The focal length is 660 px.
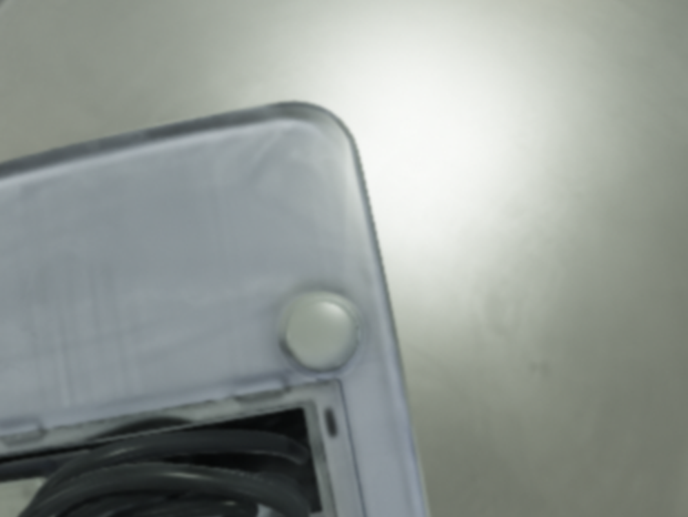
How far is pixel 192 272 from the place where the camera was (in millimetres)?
202

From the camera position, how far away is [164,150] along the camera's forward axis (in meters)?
0.210

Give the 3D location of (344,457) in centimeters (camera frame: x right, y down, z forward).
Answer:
(0.1, 6.1, 19.7)

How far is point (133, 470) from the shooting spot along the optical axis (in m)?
0.164

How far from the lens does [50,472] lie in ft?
0.681

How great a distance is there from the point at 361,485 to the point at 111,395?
0.082 m

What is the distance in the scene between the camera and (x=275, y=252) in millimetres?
206

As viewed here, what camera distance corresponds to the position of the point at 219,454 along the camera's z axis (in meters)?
0.267

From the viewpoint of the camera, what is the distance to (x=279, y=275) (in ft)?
0.669

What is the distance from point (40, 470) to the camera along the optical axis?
0.678 feet

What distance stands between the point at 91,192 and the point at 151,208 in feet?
0.071

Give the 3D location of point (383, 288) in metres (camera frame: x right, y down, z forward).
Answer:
(0.012, 0.009, 0.206)

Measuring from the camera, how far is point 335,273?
206mm

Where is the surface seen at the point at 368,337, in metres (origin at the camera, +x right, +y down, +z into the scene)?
(0.008, 0.024, 0.202)

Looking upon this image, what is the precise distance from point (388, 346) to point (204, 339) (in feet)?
0.186

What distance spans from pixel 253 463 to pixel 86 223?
0.126 m
